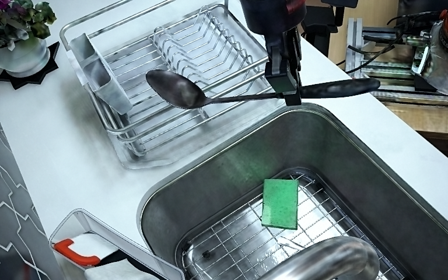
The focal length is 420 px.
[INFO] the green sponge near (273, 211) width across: 7.7 cm
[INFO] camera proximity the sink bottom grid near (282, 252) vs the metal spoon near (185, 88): The metal spoon
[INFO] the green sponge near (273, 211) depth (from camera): 92.3 cm
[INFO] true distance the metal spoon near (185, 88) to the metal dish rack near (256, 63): 14.5 cm
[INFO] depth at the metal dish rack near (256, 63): 72.2 cm
